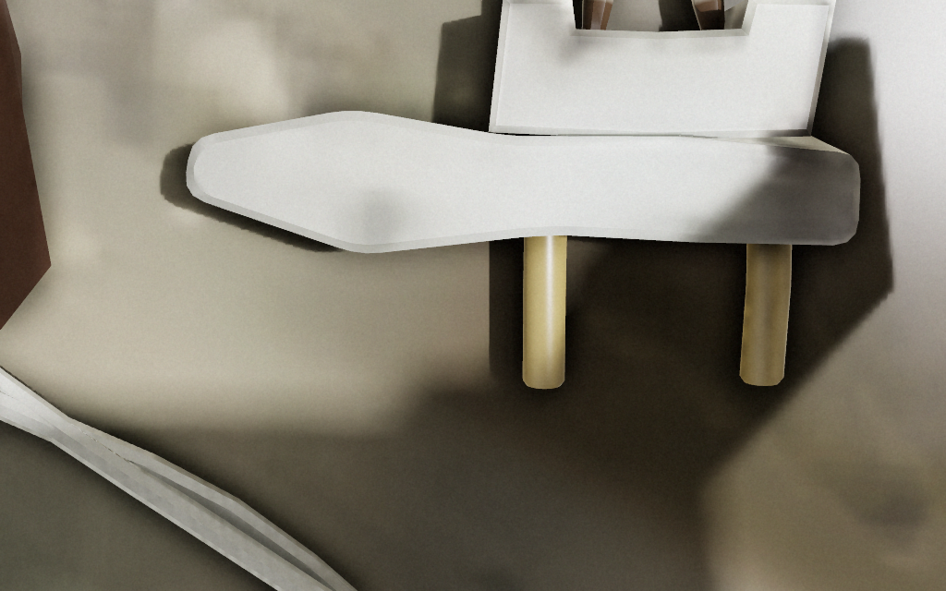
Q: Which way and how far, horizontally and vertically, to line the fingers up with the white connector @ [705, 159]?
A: Right: 16 millimetres, then down: 4 millimetres
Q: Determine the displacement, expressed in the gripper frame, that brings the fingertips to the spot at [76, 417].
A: Left: 44 millimetres, then down: 34 millimetres, then forward: 9 millimetres
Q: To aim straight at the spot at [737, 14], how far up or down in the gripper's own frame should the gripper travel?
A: Up: 6 millimetres
